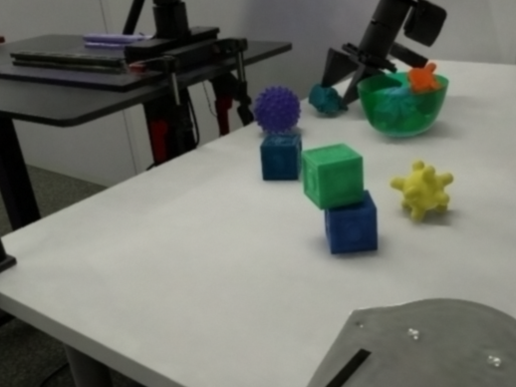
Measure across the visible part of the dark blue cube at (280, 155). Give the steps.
Physical size ≈ 7.3 cm
Endpoints: (280, 134), (280, 180)
Apparent size = 180 - 134 = 46 px
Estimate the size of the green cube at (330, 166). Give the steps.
Physical size ≈ 7.4 cm
Endpoints: (327, 145), (338, 206)
Apparent size = sqrt((338 - 327)^2 + (206 - 145)^2) = 62 px
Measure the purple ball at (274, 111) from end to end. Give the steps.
Physical size ≈ 8.1 cm
Endpoints: (260, 126), (293, 93)
Apparent size = sqrt((293 - 260)^2 + (126 - 93)^2) = 47 px
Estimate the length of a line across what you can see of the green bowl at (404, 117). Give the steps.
Physical size ≈ 13.2 cm
Endpoints: (361, 104), (443, 104)
Apparent size = 443 - 361 = 82 px
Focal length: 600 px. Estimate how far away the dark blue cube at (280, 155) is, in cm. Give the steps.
Distance from the camera = focal length * physical size / apparent size = 600 * 7.3 / 46 = 95.2 cm
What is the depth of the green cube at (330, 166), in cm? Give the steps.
Distance from the camera = focal length * physical size / apparent size = 600 * 7.4 / 62 = 71.6 cm
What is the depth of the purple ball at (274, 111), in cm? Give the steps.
Distance from the camera = focal length * physical size / apparent size = 600 * 8.1 / 47 = 103.4 cm
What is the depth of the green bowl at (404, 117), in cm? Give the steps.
Distance from the camera = focal length * physical size / apparent size = 600 * 13.2 / 82 = 96.6 cm
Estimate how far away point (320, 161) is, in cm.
66.4
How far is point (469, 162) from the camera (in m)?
0.904
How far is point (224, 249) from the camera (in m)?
0.724
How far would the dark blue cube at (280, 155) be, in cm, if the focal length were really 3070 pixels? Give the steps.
Distance from the camera = focal length * physical size / apparent size = 3070 * 7.3 / 46 = 487.2 cm
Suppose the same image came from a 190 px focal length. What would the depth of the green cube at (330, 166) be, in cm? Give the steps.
Distance from the camera = focal length * physical size / apparent size = 190 * 7.4 / 62 = 22.7 cm
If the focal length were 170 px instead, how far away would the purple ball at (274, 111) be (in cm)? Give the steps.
Distance from the camera = focal length * physical size / apparent size = 170 * 8.1 / 47 = 29.3 cm
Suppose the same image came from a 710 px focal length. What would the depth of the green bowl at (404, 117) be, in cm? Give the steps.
Distance from the camera = focal length * physical size / apparent size = 710 * 13.2 / 82 = 114.3 cm
